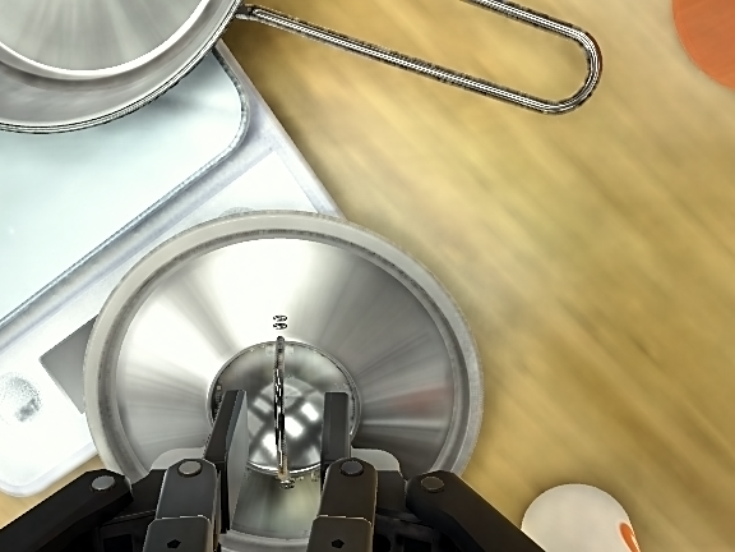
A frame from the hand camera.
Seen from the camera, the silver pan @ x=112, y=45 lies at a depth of 7.6 inches.
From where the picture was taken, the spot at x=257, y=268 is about 7.9 inches away.
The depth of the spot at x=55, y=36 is 7.6 inches.
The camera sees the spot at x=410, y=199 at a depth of 8.6 inches.
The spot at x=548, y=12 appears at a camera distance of 8.1 inches.
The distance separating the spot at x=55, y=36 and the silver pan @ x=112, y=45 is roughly 0.7 inches.
